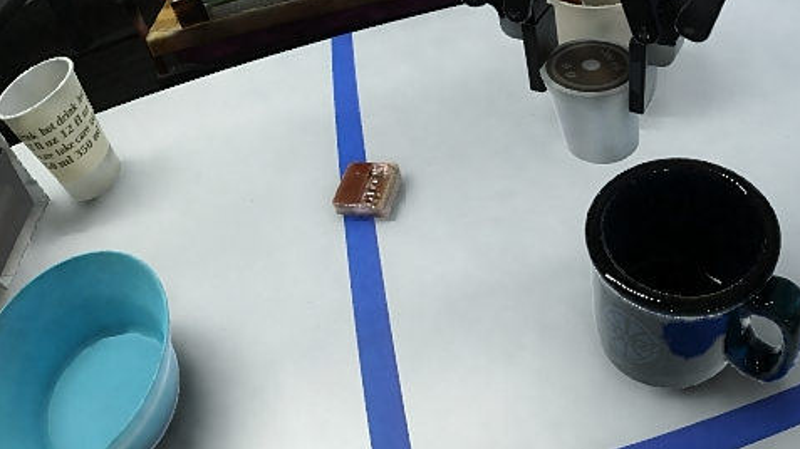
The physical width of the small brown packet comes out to 1.8 inches.
